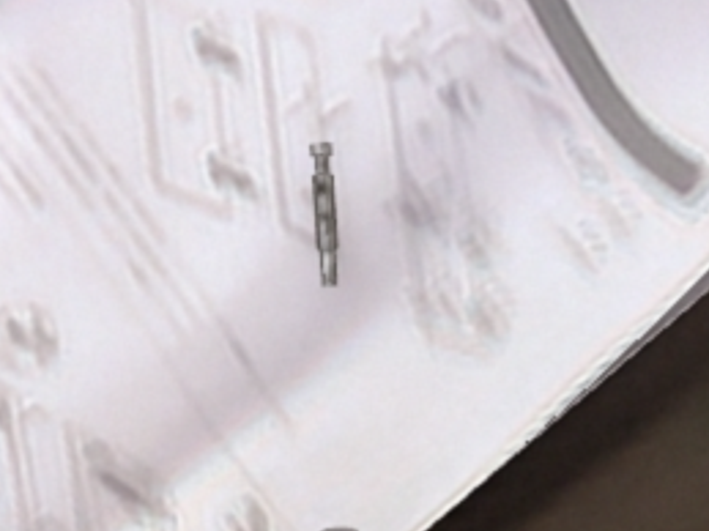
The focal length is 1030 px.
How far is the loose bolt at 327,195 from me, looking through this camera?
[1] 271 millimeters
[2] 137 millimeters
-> 1
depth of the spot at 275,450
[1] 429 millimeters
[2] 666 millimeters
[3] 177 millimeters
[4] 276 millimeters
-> 4
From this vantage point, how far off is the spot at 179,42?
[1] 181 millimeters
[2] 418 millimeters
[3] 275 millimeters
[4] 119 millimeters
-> 3
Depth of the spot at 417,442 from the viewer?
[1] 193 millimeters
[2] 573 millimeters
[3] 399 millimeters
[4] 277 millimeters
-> 4
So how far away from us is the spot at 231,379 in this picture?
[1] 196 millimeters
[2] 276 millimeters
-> 2
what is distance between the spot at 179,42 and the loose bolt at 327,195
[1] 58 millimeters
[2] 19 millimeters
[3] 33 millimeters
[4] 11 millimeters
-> 1
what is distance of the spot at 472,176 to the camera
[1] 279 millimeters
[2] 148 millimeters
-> 1
